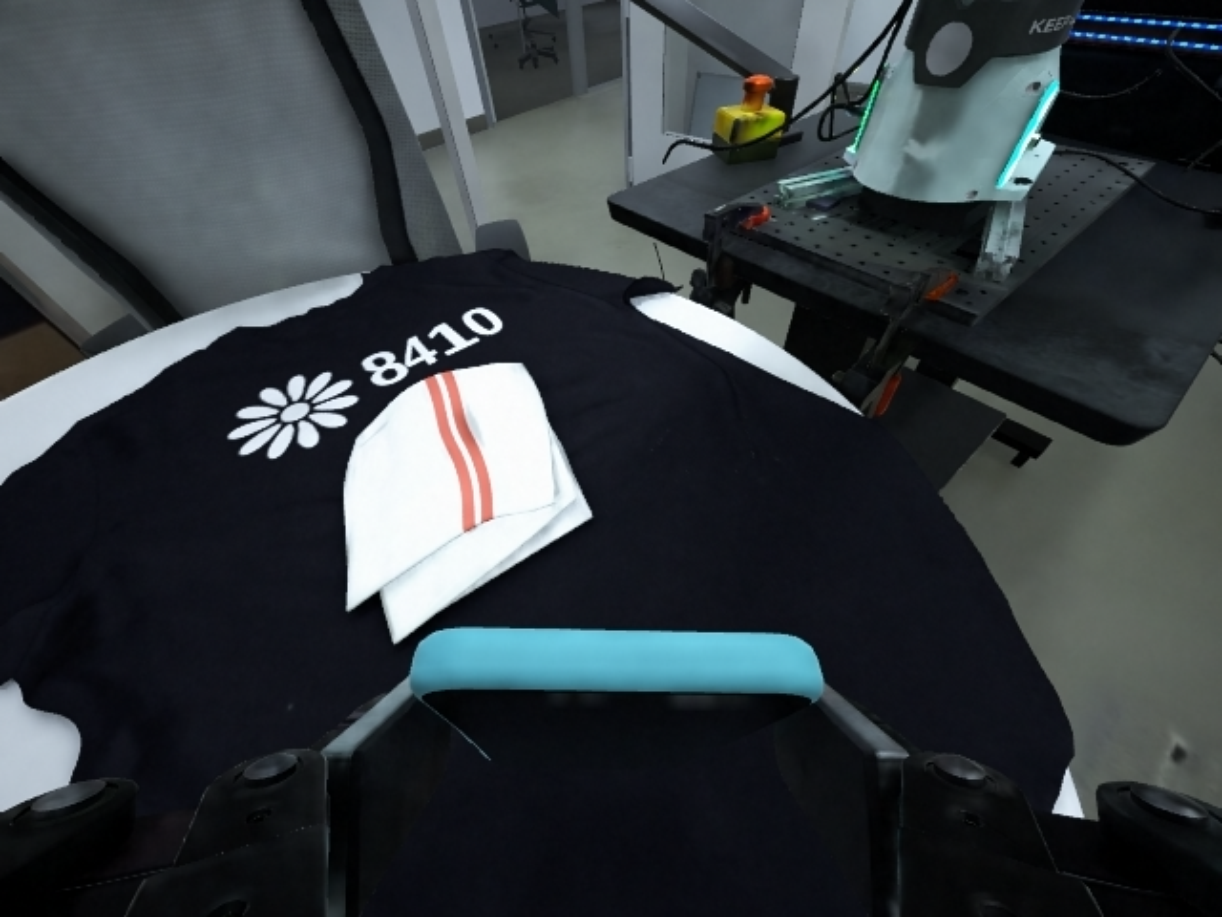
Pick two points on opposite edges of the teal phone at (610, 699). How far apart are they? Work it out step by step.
Real size ≈ 6.5 cm
Edge pixels: (420, 699), (816, 699)
Size in pixels = 816 − 420 = 396 px
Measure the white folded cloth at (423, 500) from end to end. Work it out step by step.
Real size ≈ 16.6 cm
Edge pixels: (347, 550), (547, 422)
Size in pixels = √((547 − 347)² + (550 − 422)²) = 237 px
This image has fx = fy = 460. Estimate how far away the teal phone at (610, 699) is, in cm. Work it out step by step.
Depth = focal length × real size / size in pixels = 460 × 6.5 / 396 = 7.6 cm
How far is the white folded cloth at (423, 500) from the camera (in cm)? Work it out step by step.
Depth = focal length × real size / size in pixels = 460 × 16.6 / 237 = 32.2 cm
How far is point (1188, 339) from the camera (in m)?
0.372
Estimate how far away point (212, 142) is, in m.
0.465
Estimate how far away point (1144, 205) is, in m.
0.522
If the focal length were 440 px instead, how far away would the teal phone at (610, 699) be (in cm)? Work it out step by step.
Depth = focal length × real size / size in pixels = 440 × 6.5 / 396 = 7.2 cm
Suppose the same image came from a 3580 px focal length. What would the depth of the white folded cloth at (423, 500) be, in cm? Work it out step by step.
Depth = focal length × real size / size in pixels = 3580 × 16.6 / 237 = 250.8 cm
